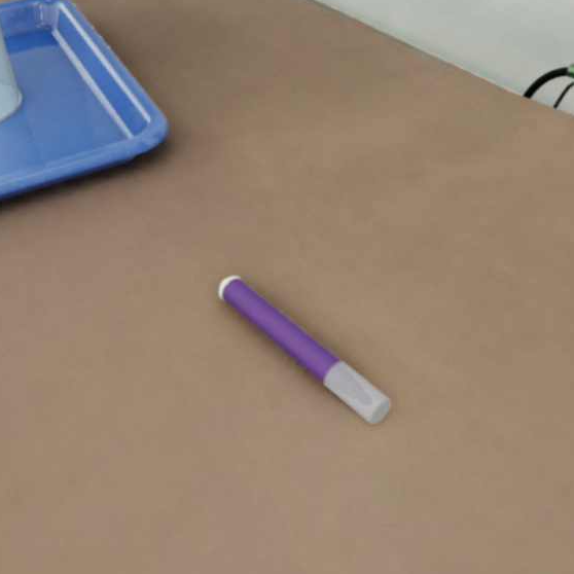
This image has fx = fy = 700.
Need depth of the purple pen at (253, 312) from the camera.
407 mm.

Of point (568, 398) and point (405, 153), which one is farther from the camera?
Point (405, 153).

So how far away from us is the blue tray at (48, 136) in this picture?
570 mm.

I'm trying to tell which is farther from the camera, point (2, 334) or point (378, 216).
Point (378, 216).

